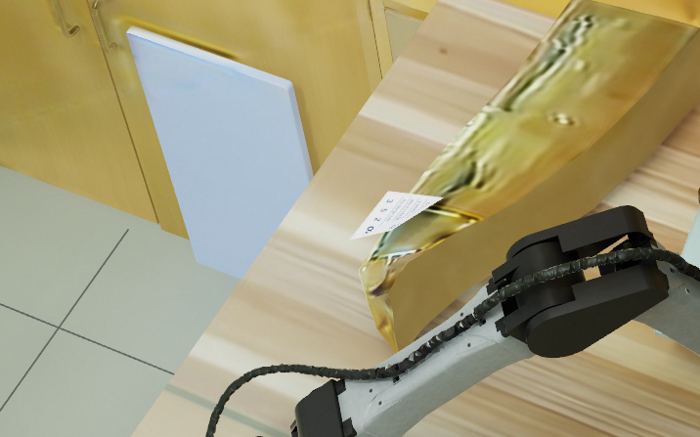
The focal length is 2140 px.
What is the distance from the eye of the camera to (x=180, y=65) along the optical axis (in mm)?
2800

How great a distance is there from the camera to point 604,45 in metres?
2.251

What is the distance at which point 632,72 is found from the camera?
221.7cm

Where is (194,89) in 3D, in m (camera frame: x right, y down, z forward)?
(-0.206, -0.171, 2.830)

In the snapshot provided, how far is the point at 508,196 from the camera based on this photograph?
7.017 feet

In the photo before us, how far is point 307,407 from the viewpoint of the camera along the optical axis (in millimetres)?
1962

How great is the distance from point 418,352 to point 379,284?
21.7cm

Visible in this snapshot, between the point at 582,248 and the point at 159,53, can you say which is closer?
the point at 582,248

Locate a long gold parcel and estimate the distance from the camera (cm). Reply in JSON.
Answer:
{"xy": [578, 79], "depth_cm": 222.8}

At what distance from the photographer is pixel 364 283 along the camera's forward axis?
83.31 inches

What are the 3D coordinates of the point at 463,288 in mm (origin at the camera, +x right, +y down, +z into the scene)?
(115, 71, 2172)

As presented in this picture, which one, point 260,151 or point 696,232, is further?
point 260,151

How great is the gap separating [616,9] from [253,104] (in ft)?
2.139

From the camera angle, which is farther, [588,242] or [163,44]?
[163,44]

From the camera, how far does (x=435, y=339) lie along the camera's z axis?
1.868 meters

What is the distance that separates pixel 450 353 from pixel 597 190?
423 mm

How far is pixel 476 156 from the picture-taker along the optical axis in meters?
2.187

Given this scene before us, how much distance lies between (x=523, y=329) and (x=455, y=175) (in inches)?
15.09
